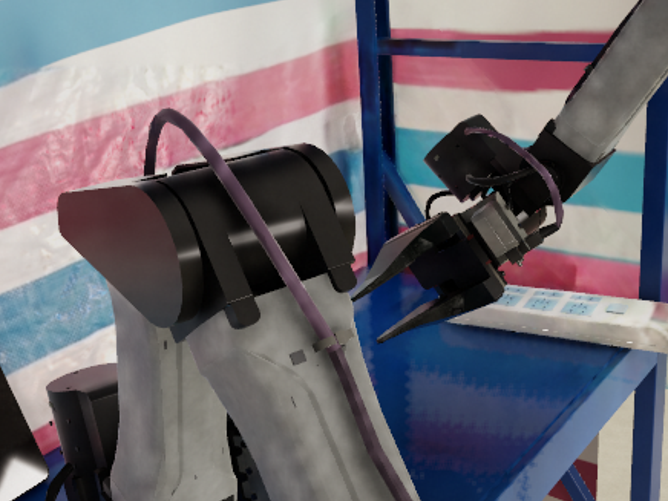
Depth-wise, the spot at pixel (x=546, y=415) exceeds the spot at pixel (x=186, y=267) by 56.5 cm.
Depth-wise, the spot at pixel (x=461, y=347) exceeds the spot at pixel (x=556, y=477) by 16.4 cm.
Depth-wise, the spot at pixel (x=491, y=340) exceeds the spot at pixel (x=193, y=333) by 69.8 cm.
The camera's distance to the spot at pixel (x=155, y=256) comes out to 41.5 cm.
The actual distance between the spot at pixel (x=461, y=347) and the spot at pixel (x=556, y=477) is close to 20.8 cm.
